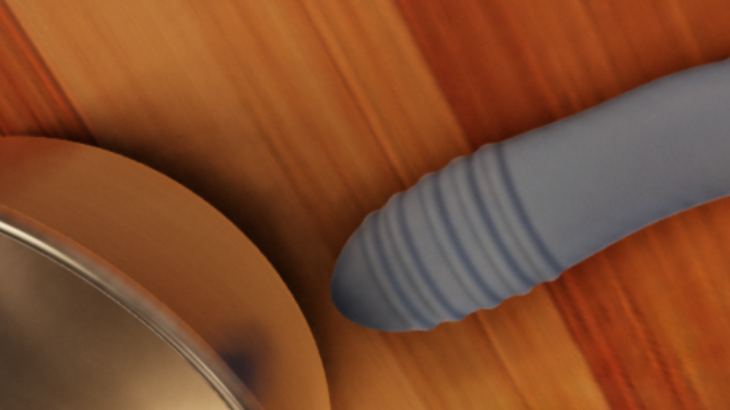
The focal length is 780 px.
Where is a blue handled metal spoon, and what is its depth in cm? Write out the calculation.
Position in the image: (578, 202)
Edges: (570, 115), (621, 238)
Size in pixels = sqrt((621 - 570)^2 + (238 - 115)^2) = 133 px
Physical size: about 1.9 cm
Depth = focal length * physical size / size in pixels = 780 * 1.9 / 133 = 11.1 cm
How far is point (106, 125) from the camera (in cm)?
13.4
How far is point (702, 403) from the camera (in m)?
0.127
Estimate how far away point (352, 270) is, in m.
0.115
